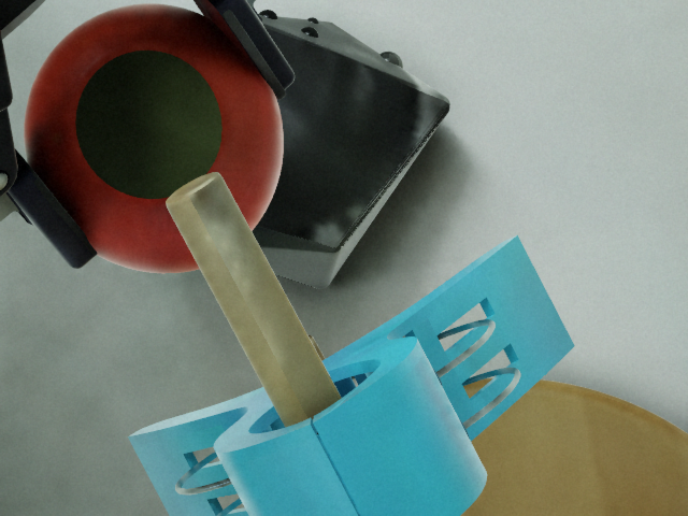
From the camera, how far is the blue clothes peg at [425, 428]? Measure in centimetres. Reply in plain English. The camera is separated from the blue clothes peg at [425, 428] by 36.4cm.
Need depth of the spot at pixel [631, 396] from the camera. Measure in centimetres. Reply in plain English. From the viewpoint of this photo, the spot at pixel [631, 396] is 68.4cm away.
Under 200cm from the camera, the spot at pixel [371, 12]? Yes.
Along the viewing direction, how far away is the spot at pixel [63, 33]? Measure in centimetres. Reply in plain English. The spot at pixel [63, 33] appears at a camera distance of 70.9cm.
